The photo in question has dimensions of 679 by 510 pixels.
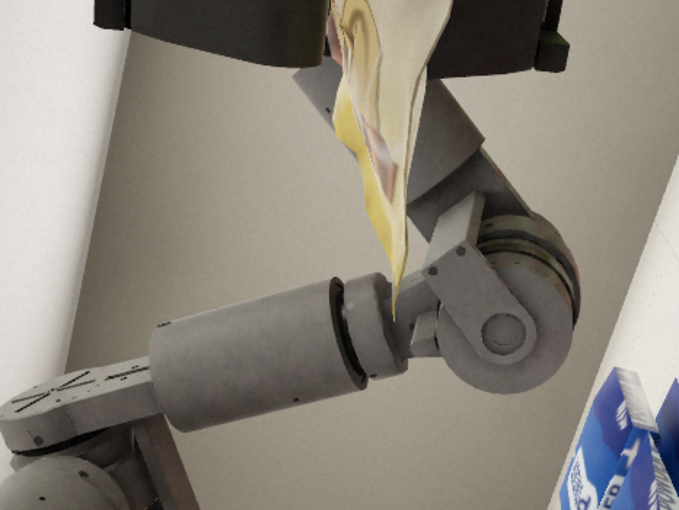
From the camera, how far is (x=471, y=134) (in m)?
0.738

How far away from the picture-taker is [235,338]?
0.721 metres

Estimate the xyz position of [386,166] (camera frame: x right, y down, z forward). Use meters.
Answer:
(0.010, -0.019, 0.255)

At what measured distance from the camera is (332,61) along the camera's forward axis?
71.8 cm

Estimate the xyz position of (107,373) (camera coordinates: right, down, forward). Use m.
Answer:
(-0.156, 0.080, 0.786)

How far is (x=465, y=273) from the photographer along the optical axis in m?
0.638

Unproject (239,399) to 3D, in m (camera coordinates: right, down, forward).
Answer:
(-0.062, 0.090, 0.726)

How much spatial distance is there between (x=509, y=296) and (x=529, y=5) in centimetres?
31.0

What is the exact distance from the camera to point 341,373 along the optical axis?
710 millimetres

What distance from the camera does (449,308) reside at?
644 mm

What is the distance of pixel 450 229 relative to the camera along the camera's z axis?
68.8 centimetres

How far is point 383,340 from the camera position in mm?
703

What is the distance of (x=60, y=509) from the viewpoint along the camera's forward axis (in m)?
0.670

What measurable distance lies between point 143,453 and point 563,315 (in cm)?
29.5
